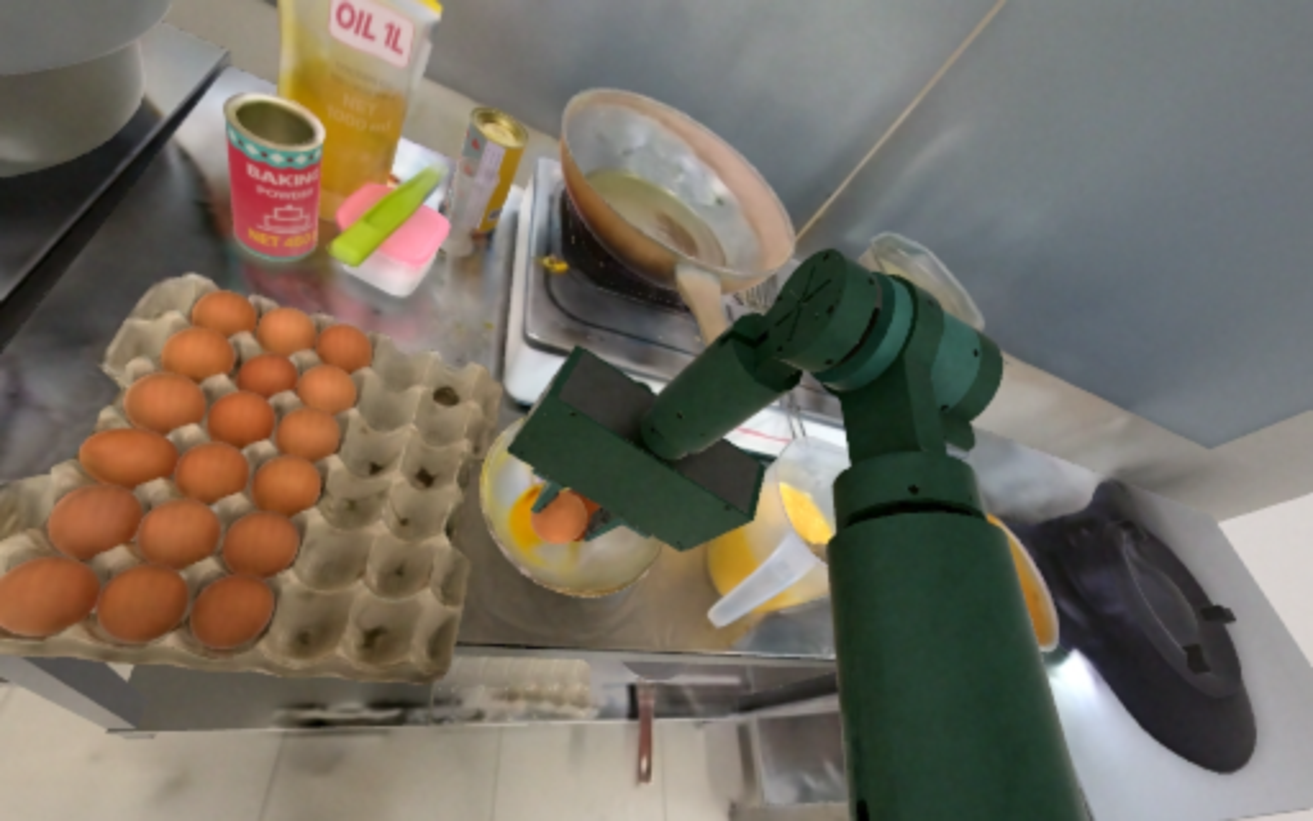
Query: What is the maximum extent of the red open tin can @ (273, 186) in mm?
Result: It measures roughly 154 millimeters.
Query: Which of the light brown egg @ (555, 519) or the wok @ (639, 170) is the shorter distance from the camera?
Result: the light brown egg
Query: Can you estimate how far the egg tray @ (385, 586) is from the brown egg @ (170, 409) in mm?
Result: approx 207 millimeters
